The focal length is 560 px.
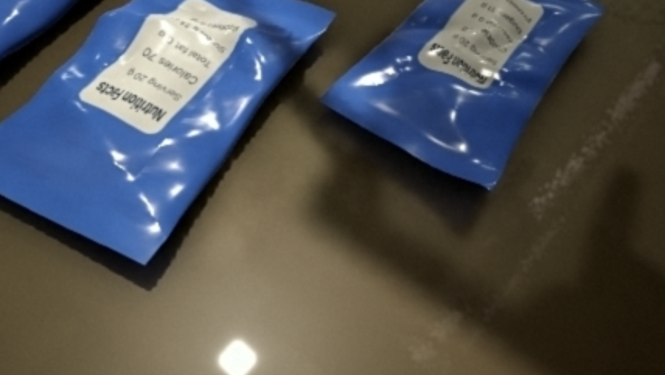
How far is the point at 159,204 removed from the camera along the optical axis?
120mm

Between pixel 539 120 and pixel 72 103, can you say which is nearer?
pixel 72 103

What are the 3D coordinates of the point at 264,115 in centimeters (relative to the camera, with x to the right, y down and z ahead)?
(-1.8, -1.9, 14.8)

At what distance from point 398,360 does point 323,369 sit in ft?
0.054

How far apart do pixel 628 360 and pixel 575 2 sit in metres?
0.113

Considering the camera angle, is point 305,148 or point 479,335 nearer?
point 479,335

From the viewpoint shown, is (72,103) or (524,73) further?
(524,73)

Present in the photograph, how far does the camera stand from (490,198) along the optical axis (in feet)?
0.473

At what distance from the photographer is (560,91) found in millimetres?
169

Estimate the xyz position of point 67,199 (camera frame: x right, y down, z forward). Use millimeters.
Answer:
(-56, 3, 120)

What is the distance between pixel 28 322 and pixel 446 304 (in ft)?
0.289

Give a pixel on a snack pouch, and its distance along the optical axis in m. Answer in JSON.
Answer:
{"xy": [438, 106], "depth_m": 0.144}

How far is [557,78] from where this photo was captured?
17.2 centimetres

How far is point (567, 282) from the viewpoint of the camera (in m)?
0.134

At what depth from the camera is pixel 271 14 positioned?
0.160 metres

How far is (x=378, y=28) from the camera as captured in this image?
172mm

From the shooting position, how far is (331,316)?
0.122 metres

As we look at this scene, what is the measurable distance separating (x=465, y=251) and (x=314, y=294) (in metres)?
0.039
